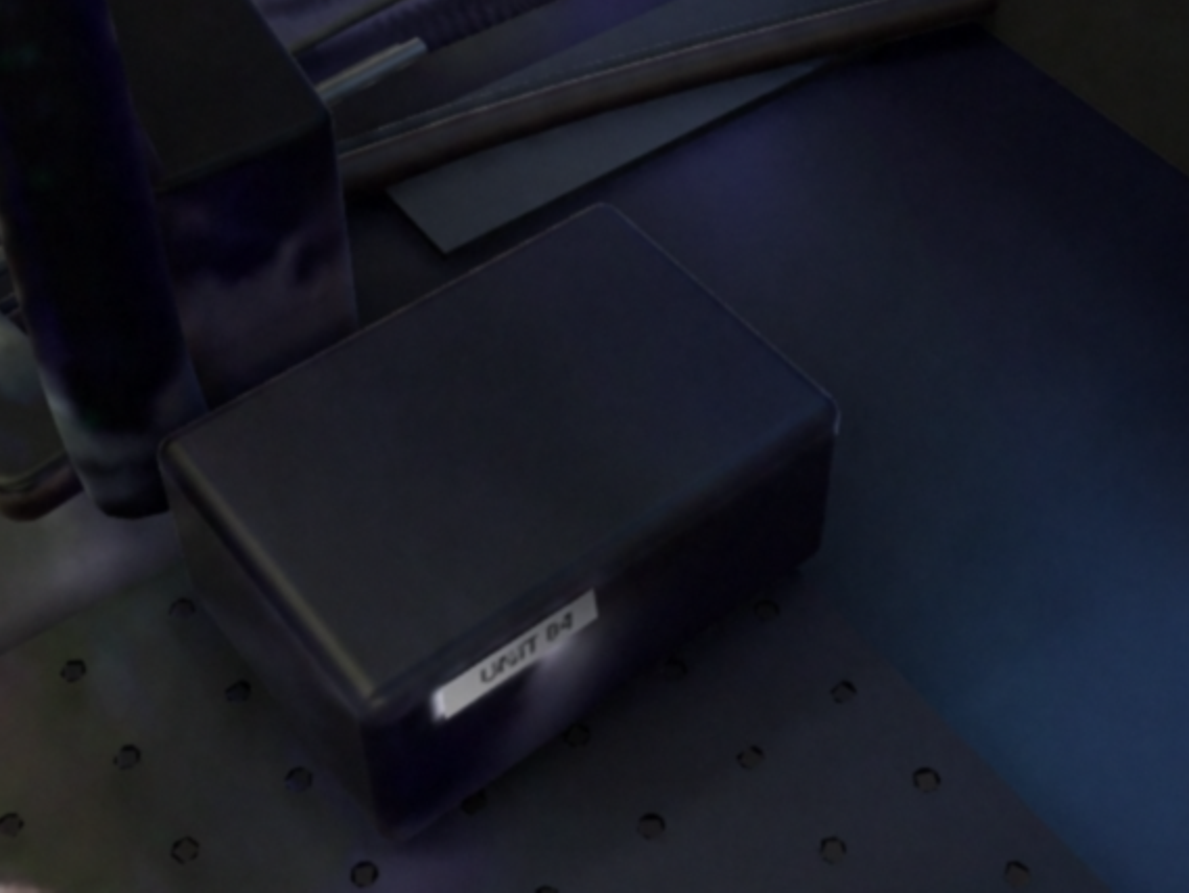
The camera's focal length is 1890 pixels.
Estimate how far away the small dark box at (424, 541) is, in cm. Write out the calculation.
True span ≈ 12.3 cm
Edges: (249, 664), (743, 320)
Span in pixels = √((743 - 249)² + (664 - 320)²) = 602 px
Depth = focal length · true span / span in pixels = 1890 · 12.3 / 602 = 38.6 cm
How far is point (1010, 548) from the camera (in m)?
0.450
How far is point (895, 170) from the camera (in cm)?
54.8
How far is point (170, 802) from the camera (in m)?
0.378
